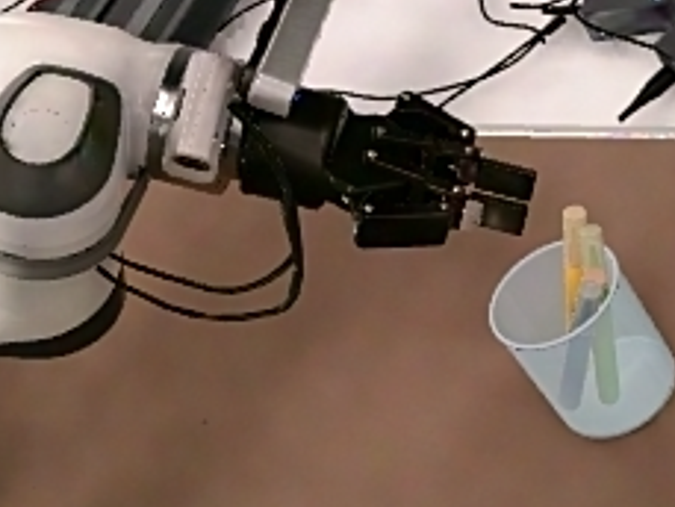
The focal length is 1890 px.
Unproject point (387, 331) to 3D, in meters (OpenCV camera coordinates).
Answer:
(0.037, 0.058, 1.400)

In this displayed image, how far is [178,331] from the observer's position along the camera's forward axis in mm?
1540

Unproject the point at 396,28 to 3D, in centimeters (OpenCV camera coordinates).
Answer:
(5.3, -20.3, 168.8)

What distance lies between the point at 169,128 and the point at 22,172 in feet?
0.35

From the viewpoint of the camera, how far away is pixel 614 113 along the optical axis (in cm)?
143.8

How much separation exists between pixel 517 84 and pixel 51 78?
1.670ft

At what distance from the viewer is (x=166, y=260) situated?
1.62 meters

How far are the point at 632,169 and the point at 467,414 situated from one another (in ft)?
0.75

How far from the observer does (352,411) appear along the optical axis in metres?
1.36

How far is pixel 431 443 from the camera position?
1.29m

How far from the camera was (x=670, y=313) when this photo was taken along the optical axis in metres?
1.26

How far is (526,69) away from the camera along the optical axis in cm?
153.9

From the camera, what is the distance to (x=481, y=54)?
158.7 cm

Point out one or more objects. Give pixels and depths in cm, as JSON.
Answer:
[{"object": "translucent container", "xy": [611, 390], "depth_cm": 117.8}]
